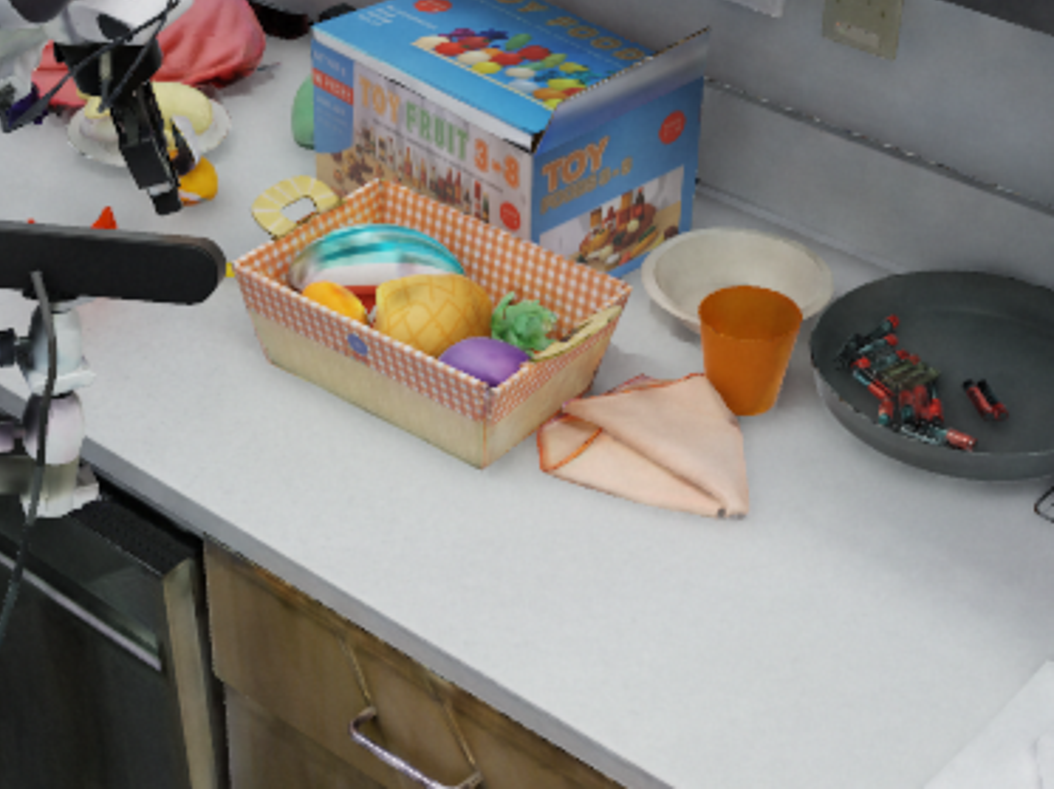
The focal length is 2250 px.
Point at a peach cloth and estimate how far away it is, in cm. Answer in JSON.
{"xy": [665, 448], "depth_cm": 170.5}
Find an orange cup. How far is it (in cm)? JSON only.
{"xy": [750, 363], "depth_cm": 172.8}
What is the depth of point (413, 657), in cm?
159.0
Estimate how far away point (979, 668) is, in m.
1.530
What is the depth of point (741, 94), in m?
1.991
